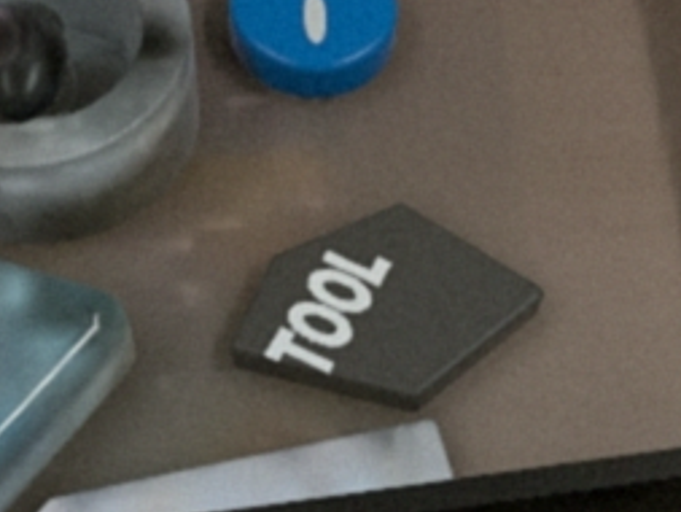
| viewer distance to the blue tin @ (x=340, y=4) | 47.7 cm |
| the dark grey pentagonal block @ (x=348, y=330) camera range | 41.4 cm |
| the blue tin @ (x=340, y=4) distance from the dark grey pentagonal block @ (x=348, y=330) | 13.2 cm |
